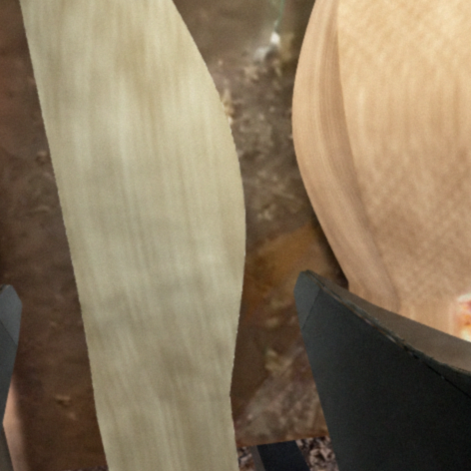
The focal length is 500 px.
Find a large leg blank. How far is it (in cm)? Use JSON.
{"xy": [153, 410], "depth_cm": 20.4}
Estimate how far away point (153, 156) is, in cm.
16.7
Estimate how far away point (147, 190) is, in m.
0.17
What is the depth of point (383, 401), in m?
0.10
